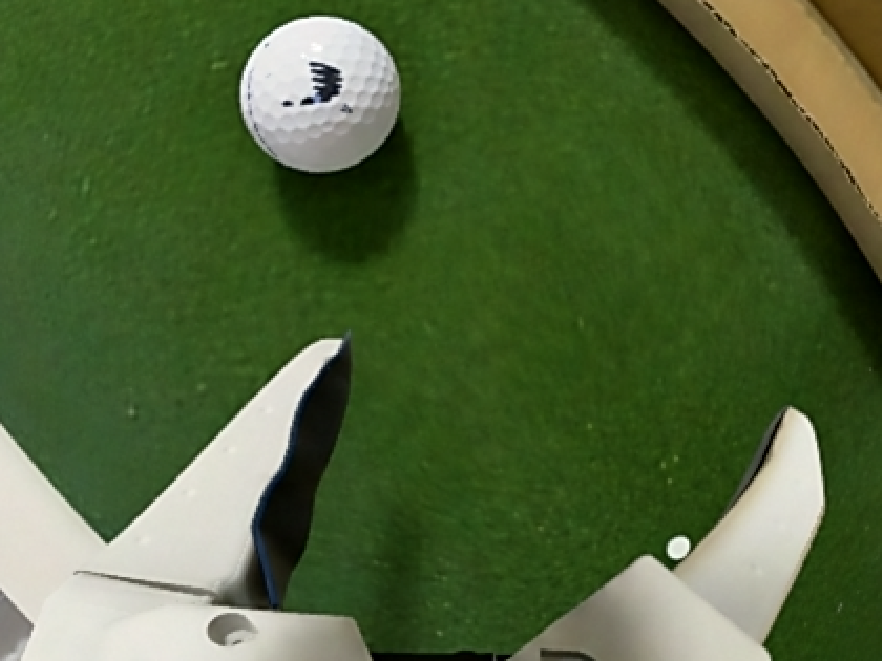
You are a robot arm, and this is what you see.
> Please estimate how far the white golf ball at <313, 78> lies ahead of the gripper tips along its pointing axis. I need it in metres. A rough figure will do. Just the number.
0.05
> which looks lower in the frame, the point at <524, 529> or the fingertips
The point at <524, 529>.
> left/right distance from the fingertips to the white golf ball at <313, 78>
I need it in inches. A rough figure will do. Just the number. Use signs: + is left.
+1
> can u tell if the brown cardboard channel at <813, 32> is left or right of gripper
right
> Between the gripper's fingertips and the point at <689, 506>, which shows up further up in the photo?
The gripper's fingertips.
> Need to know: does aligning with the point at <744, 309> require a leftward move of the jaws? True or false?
False.
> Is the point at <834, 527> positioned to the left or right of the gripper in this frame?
right
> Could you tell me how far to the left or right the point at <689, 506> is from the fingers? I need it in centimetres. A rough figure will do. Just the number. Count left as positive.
-9
